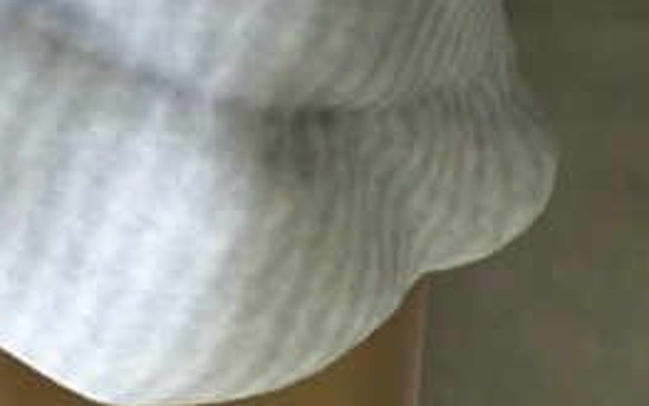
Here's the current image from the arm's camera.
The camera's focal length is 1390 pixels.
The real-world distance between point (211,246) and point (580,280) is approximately 67 cm.
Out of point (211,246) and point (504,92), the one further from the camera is point (504,92).
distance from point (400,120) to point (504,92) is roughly 3 cm
